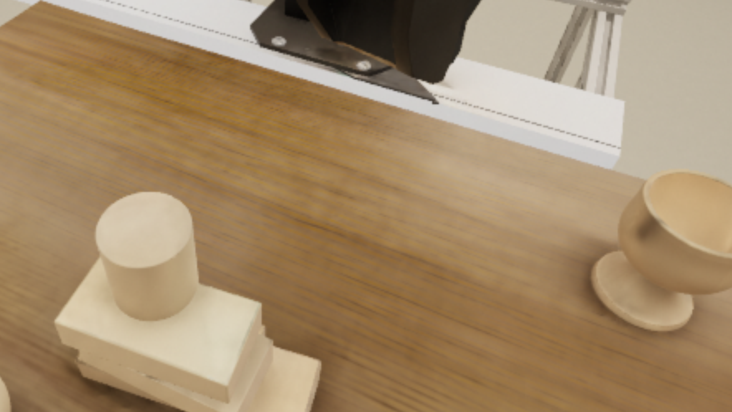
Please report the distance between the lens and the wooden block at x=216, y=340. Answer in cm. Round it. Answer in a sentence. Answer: Looking through the camera, the wooden block at x=216, y=340 is about 18 cm away.
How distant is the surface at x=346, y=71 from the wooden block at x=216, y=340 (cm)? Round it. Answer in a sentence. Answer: The wooden block at x=216, y=340 and the surface at x=346, y=71 sit about 26 cm from each other.
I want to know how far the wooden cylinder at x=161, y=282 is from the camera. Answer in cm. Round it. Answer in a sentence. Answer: The estimated depth of the wooden cylinder at x=161, y=282 from the camera is 16 cm.
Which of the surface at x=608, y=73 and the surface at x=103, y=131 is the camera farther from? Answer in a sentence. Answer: Ranking the surface at x=608, y=73 and the surface at x=103, y=131 by depth, the farther comes out as the surface at x=608, y=73.
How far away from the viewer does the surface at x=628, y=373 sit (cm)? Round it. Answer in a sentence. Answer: The surface at x=628, y=373 sits 26 cm from the camera.
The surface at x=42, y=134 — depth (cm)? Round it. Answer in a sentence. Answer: Looking through the camera, the surface at x=42, y=134 is about 30 cm away.
